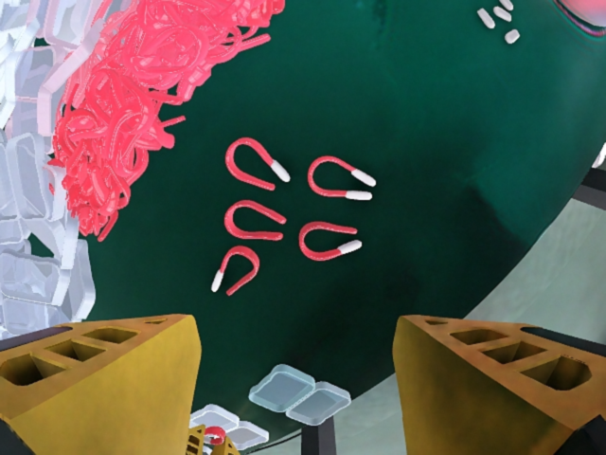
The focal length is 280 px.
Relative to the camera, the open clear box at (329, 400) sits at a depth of 9 inches.
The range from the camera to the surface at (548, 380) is 1 inch.
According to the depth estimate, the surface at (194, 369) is 3 inches from the camera.
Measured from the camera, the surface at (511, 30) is 5 inches away.
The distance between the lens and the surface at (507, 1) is 5 inches.
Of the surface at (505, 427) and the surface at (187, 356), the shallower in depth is the surface at (505, 427).
